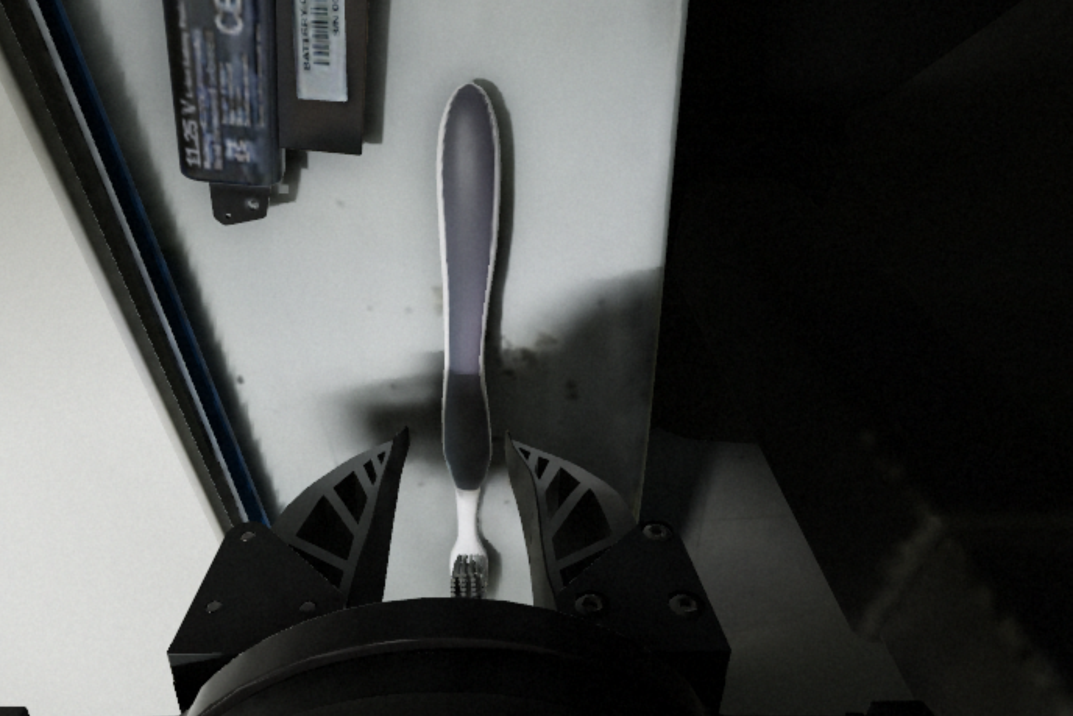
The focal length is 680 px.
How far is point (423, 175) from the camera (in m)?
0.175
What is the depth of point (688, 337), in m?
0.964
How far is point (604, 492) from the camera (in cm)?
14.8
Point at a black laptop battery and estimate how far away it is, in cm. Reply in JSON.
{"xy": [231, 42], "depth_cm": 14.0}
